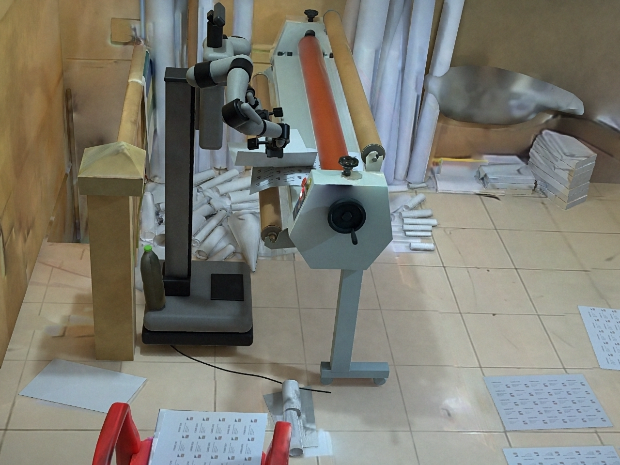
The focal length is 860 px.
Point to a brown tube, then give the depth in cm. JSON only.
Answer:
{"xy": [372, 138], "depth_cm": 326.0}

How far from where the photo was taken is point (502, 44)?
16.448 ft

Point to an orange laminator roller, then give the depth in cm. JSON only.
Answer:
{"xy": [324, 124], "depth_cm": 368.9}

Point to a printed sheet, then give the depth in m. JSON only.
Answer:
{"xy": [570, 399], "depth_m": 3.790}

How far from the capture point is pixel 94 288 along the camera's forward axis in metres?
3.52

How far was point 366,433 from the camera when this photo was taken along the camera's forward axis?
138.06 inches

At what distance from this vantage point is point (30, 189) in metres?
4.11

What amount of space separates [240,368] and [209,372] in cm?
13.4

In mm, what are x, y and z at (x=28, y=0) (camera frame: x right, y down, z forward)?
(-1290, -1064, 3920)

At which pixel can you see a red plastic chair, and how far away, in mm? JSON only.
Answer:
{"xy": [111, 432], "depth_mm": 2514}

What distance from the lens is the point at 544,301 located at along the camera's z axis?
14.470 ft

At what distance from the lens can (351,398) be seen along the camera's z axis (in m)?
3.67

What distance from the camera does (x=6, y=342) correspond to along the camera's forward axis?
3708mm

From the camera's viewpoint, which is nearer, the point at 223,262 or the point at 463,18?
the point at 223,262

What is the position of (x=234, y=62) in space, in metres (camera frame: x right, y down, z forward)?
(-0.274, -0.620, 3.117)

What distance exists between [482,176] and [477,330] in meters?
1.50

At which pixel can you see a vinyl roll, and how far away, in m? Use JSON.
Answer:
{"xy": [409, 94], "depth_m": 4.949}

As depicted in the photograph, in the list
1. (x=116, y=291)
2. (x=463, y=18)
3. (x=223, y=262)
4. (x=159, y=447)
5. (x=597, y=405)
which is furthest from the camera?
(x=463, y=18)

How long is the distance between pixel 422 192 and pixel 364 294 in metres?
1.19

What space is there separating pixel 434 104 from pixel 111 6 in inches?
75.84

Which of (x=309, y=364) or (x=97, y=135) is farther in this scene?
(x=97, y=135)

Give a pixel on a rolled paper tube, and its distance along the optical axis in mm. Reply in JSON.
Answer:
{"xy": [294, 406], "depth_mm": 3515}

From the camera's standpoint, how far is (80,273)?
4247 mm
